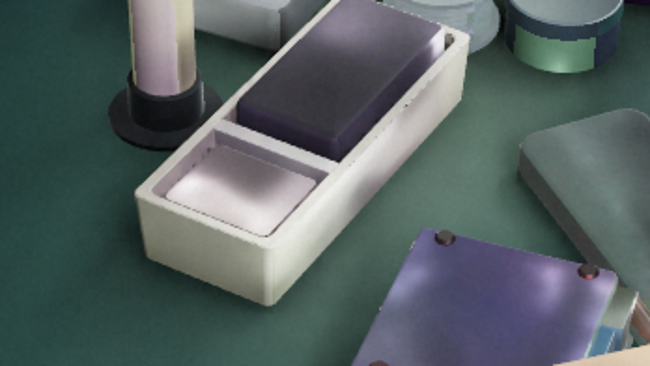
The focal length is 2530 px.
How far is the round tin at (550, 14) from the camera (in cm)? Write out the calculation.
True size ≈ 5.4 cm
Endpoints: (506, 14), (621, 14)
Size in the image = 621 - 506 = 115 px
Distance = focal length × true size / size in the image = 2530 × 5.4 / 115 = 118.8 cm
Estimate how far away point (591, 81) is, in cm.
118.2
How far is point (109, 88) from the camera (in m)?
1.157
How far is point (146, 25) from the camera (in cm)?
109.5
